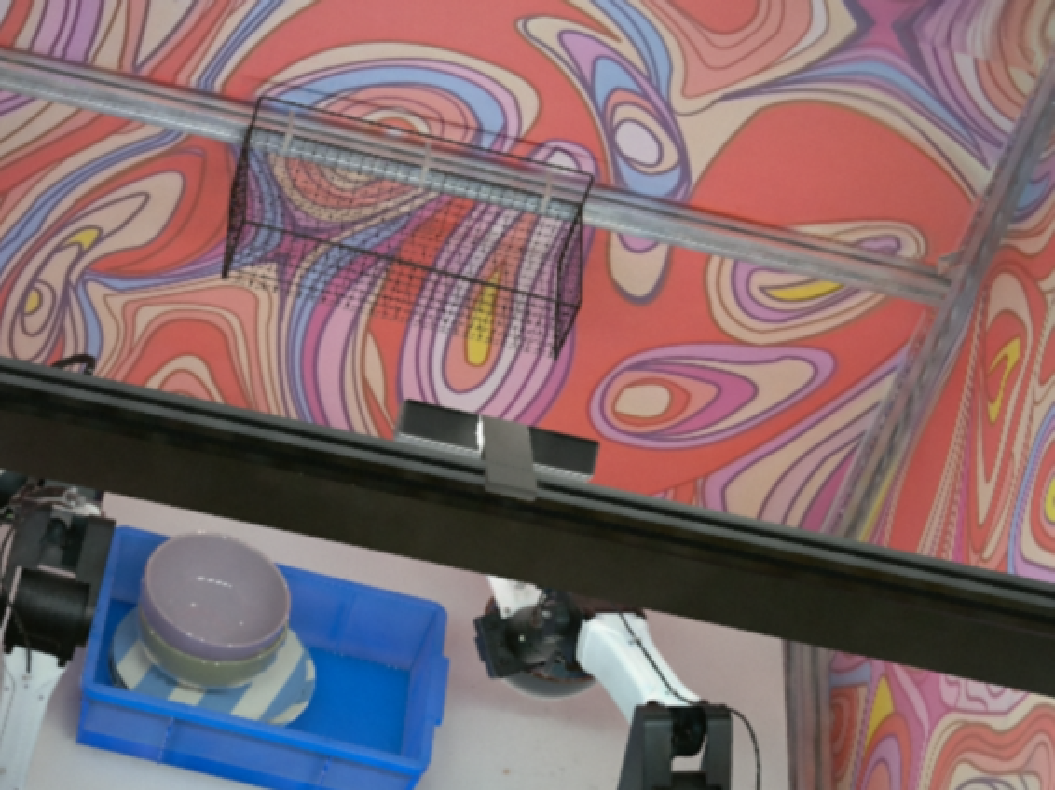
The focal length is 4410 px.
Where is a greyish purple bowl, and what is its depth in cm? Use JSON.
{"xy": [192, 572], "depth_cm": 453.4}
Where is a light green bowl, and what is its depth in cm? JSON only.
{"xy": [230, 671], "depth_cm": 444.4}
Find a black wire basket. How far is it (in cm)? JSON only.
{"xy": [239, 176], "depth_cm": 450.2}
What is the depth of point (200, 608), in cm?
452.7
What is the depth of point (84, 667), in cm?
441.4
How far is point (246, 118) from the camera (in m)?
4.509
